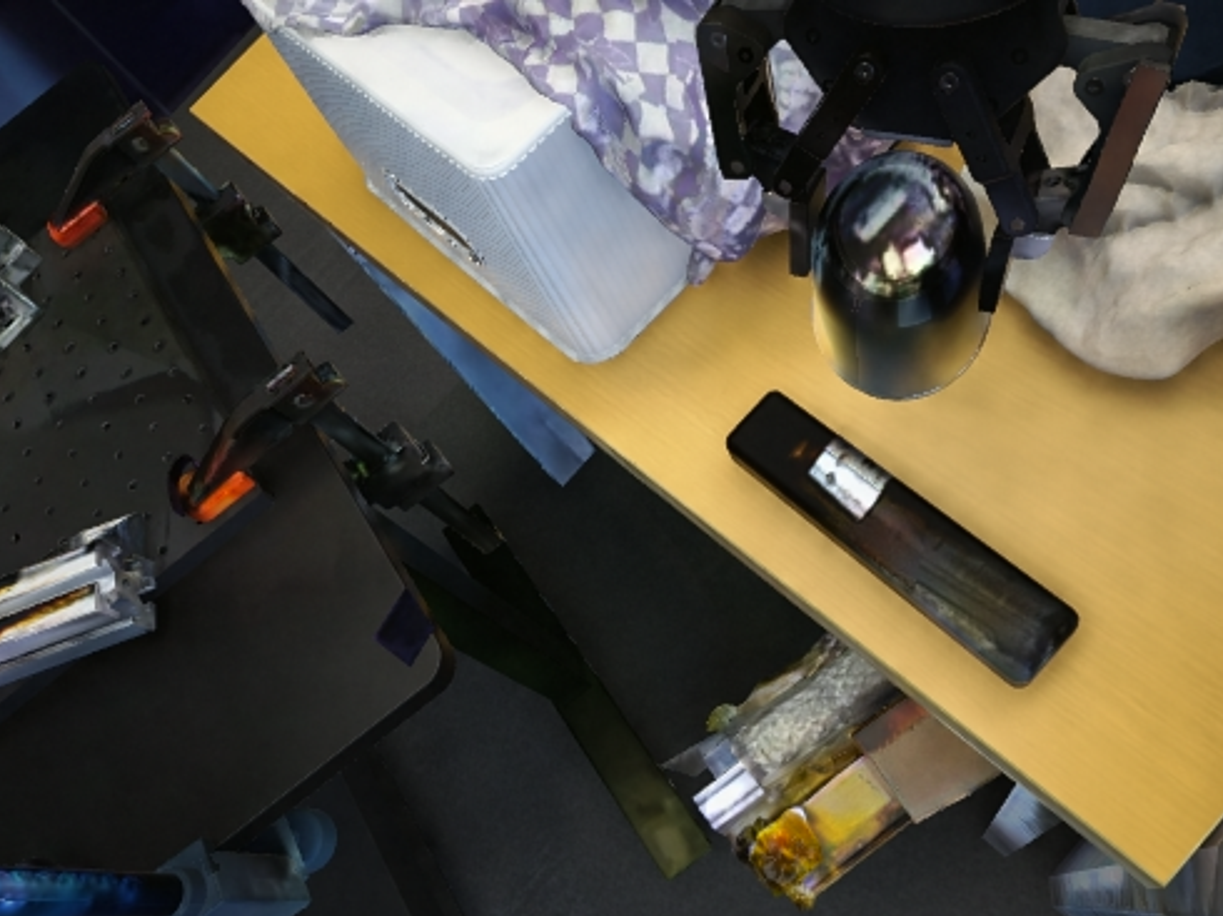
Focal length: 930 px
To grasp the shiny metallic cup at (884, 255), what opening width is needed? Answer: around 0.060 metres
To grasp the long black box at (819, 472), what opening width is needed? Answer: around 0.046 metres
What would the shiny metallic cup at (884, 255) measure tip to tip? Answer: around 0.093 metres
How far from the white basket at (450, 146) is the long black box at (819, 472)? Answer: around 0.250 metres
